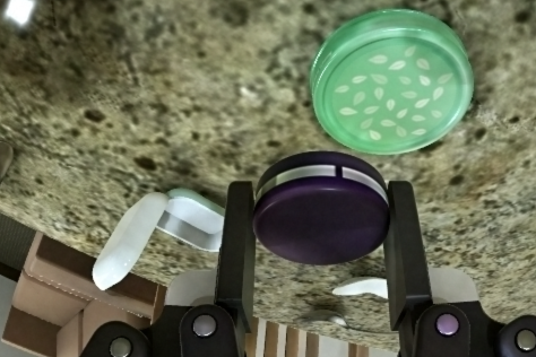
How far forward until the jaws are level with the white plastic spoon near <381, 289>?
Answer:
7.4 centimeters
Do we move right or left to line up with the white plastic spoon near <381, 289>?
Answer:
Right
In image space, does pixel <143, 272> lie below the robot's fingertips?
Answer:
Yes
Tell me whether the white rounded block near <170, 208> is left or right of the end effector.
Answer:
Left
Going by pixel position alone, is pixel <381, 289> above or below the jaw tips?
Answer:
Below
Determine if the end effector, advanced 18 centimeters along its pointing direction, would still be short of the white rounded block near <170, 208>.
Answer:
No
